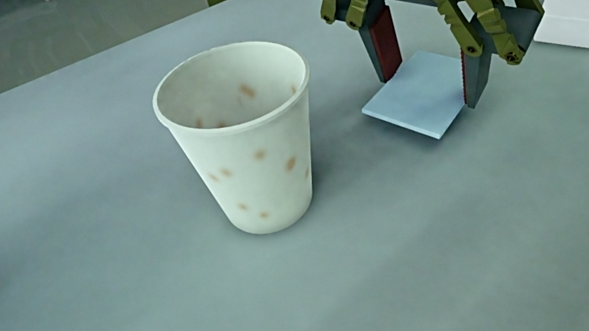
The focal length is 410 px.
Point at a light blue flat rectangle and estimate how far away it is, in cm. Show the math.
Pixel: (411, 96)
Edges: (390, 78), (464, 104)
Apparent size = sqrt((464 - 390)^2 + (104 - 78)^2) = 78 px
Actual size ≈ 5.6 cm
Depth = focal length * actual size / apparent size = 410 * 5.6 / 78 = 29.4 cm
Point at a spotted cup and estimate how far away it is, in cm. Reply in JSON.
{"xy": [249, 165], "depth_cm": 19.1}
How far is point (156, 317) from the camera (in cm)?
20.6
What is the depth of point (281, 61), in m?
0.22
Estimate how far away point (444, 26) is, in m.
0.39
